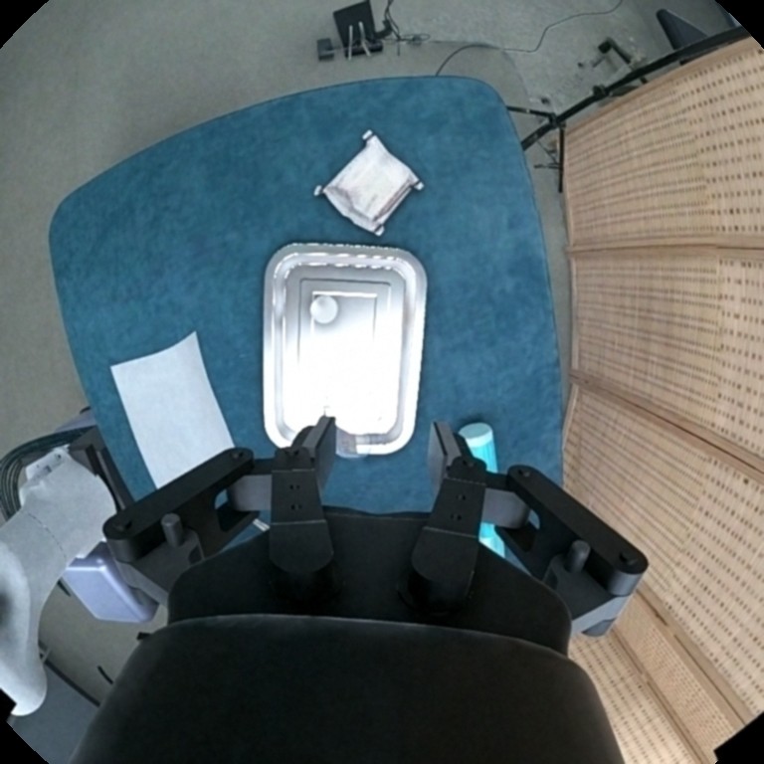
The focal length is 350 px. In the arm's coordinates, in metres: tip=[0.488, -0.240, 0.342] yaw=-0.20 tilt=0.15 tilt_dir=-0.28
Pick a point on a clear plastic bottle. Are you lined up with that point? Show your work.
Clear plastic bottle: at (360, 439)
Going straight down, the gripper lands at: (354, 341)
Offset right in the picture ≈ 0.004 m
Offset up in the picture ≈ -0.080 m
Picture right, in the arm's axes = (cos(yaw), sin(yaw)) = (cos(-0.20), sin(-0.20)) = (0.980, -0.199)
Picture up, in the arm's axes = (-sin(yaw), cos(yaw)) = (0.199, 0.980)
Move = offset right · picture right + offset up · picture up = 0.004 · (0.980, -0.199) + (-0.080) · (0.199, 0.980) = (-0.012, -0.079) m
New position = tip + move = (0.488, -0.240) + (-0.012, -0.079) = (0.476, -0.319) m
Length of the move = √((-0.012)² + (-0.079)²) = 0.080 m
Lined up (within 0.02 m)? 0.080 ≥ 0.02, so no
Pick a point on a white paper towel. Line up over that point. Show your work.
White paper towel: at (171, 447)
Going straight down, the gripper lands at: (354, 341)
Offset right in the picture ≈ -0.262 m
Offset up in the picture ≈ -0.155 m
Picture right, in the arm's axes = (cos(yaw), sin(yaw)) = (cos(-0.20), sin(-0.20)) = (0.980, -0.199)
Picture up, in the arm's axes = (-sin(yaw), cos(yaw)) = (0.199, 0.980)
Move = offset right · picture right + offset up · picture up = -0.262 · (0.980, -0.199) + (-0.155) · (0.199, 0.980) = (-0.288, -0.100) m
New position = tip + move = (0.488, -0.240) + (-0.288, -0.100) = (0.200, -0.340) m
Length of the move = √((-0.288)² + (-0.100)²) = 0.305 m
Lined up before the move (within 0.02 m)? 0.305 ≥ 0.02, so no
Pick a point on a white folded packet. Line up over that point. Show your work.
White folded packet: at (363, 181)
Going straight down, the gripper lands at: (354, 341)
Offset right in the picture ≈ 0.000 m
Offset up in the picture ≈ 0.194 m
Picture right, in the arm's axes = (cos(yaw), sin(yaw)) = (cos(-0.20), sin(-0.20)) = (0.980, -0.199)
Picture up, in the arm's axes = (-sin(yaw), cos(yaw)) = (0.199, 0.980)
Move = offset right · picture right + offset up · picture up = 0.000 · (0.980, -0.199) + 0.194 · (0.199, 0.980) = (0.039, 0.190) m
New position = tip + move = (0.488, -0.240) + (0.039, 0.190) = (0.527, -0.050) m
Length of the move = √(0.039² + 0.190²) = 0.194 m
Lined up before the move (within 0.02 m)? 0.194 ≥ 0.02, so no
